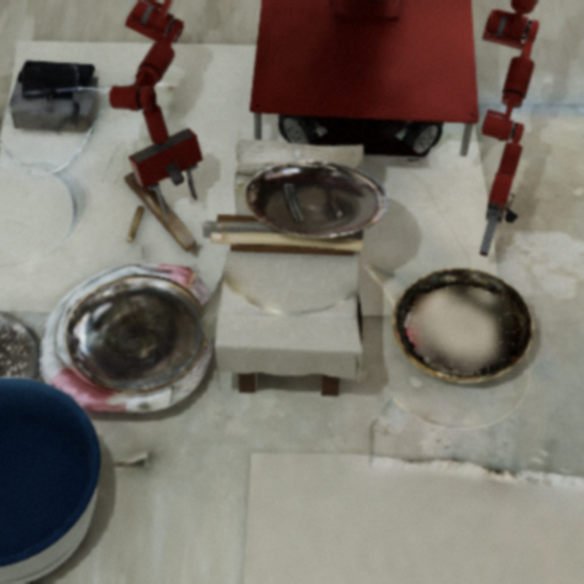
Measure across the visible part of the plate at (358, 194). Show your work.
Real size ~ 32.3 cm
Edge pixels: (243, 199), (388, 199)
Size in the image = 388 - 243 = 145 px
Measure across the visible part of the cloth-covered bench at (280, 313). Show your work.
Real size ~ 34.8 cm
Edge pixels: (200, 315), (361, 313)
Size in the image = sqrt((361 - 200)**2 + (315 - 313)**2) = 161 px
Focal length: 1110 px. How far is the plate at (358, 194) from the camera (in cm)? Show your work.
Depth = focal length * real size / size in the image = 1110 * 32.3 / 145 = 247.3 cm
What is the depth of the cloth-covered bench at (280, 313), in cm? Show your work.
Depth = focal length * real size / size in the image = 1110 * 34.8 / 161 = 239.9 cm
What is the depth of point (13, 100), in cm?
303.5
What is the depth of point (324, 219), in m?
2.459
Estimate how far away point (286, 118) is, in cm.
293.7
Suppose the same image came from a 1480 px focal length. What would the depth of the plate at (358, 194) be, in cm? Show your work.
Depth = focal length * real size / size in the image = 1480 * 32.3 / 145 = 329.7 cm
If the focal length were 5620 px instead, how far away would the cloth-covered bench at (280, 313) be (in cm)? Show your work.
Depth = focal length * real size / size in the image = 5620 * 34.8 / 161 = 1214.8 cm
